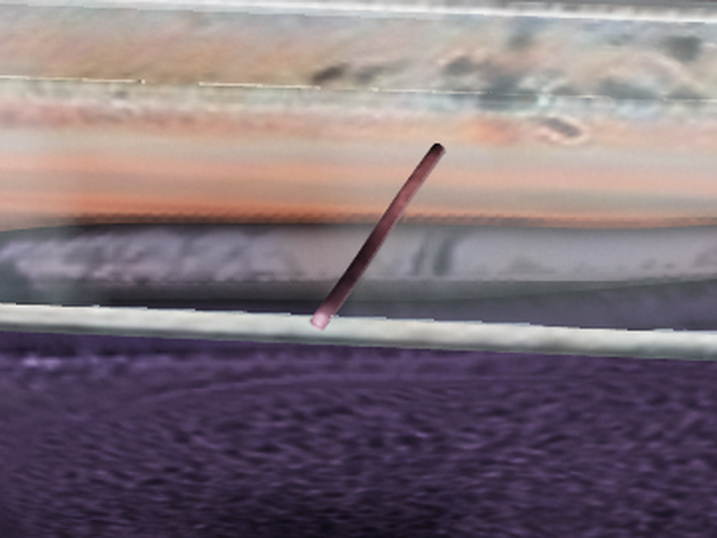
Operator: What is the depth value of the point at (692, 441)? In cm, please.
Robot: 10.8 centimeters
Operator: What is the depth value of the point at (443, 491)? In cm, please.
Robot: 11.3 centimeters
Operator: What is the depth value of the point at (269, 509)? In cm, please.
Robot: 11.6 centimeters
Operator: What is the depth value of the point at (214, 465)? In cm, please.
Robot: 10.3 centimeters
